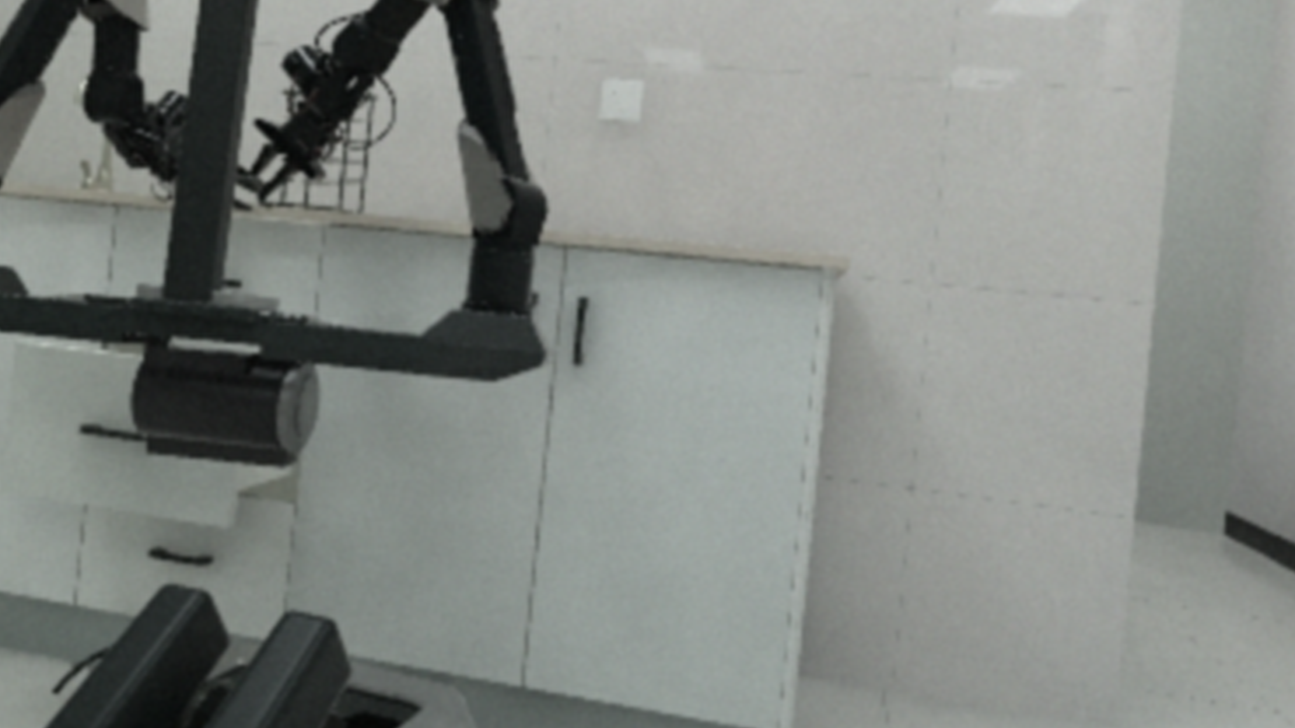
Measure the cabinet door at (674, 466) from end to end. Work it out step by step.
Physical size ≈ 66.4 cm
Edge pixels: (650, 710), (695, 259)
Size in pixels = √((695 - 650)² + (710 - 259)²) = 453 px
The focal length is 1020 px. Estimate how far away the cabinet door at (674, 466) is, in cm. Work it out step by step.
Depth = focal length × physical size / size in pixels = 1020 × 66.4 / 453 = 149.5 cm
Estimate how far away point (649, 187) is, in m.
2.100
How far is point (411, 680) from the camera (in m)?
1.154
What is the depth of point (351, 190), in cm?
223.1
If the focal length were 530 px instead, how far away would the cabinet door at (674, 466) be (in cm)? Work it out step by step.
Depth = focal length × physical size / size in pixels = 530 × 66.4 / 453 = 77.7 cm
